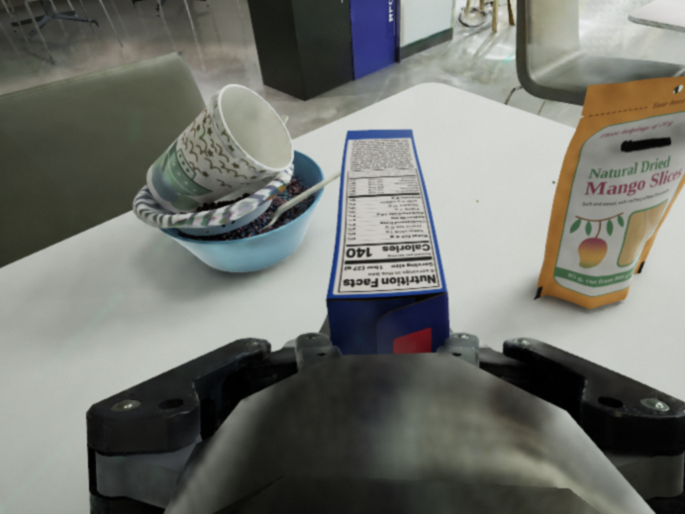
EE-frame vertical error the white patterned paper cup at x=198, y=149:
0.106 meters up
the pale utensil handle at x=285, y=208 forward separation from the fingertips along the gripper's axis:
0.255 meters
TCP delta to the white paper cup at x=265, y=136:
0.118 meters to the left, then 0.127 meters up, then 0.259 meters forward
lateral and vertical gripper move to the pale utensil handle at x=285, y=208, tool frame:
0.098 meters to the left, then 0.054 meters up
